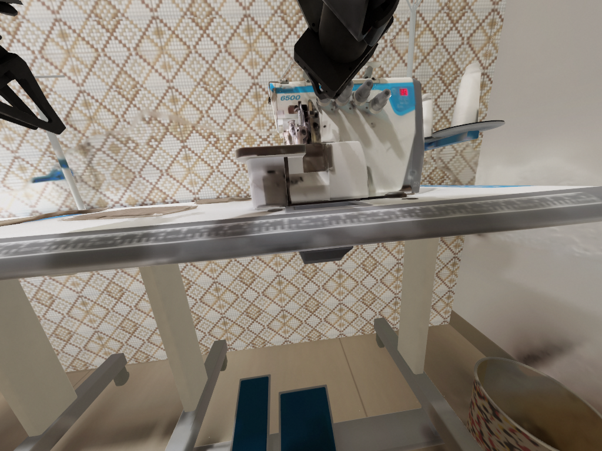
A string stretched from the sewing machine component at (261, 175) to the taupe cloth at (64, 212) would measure 0.610 m.
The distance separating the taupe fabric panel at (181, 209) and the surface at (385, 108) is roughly 0.467 m.
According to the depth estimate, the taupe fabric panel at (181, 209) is 0.384 m from the camera.
